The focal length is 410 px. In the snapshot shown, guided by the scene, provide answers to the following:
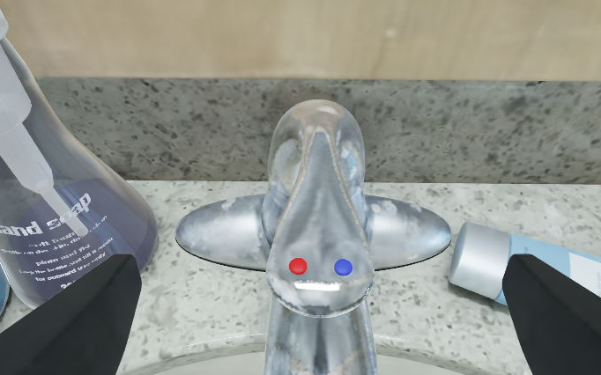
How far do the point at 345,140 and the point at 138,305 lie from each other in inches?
5.64

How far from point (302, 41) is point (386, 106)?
0.059 meters

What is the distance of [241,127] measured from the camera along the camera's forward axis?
237mm

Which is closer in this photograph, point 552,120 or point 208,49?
point 208,49

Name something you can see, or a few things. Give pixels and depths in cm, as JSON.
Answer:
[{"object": "tap", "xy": [317, 225], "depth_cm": 10.0}]

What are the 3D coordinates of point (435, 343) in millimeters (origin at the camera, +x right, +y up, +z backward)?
(67, -77, -203)

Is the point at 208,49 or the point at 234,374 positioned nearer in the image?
the point at 208,49

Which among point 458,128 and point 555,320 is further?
point 458,128

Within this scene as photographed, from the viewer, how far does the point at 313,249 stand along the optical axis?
9.5 centimetres

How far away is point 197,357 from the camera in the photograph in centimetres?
20.8

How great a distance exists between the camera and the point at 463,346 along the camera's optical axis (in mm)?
202

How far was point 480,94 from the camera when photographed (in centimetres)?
21.8

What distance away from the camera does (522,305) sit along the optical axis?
0.088m

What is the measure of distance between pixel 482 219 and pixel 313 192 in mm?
182

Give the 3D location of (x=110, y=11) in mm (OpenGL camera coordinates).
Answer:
(-85, 79, -187)

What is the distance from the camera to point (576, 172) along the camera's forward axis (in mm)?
262

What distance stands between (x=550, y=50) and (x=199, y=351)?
225 millimetres

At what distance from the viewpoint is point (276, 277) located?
9.2 cm
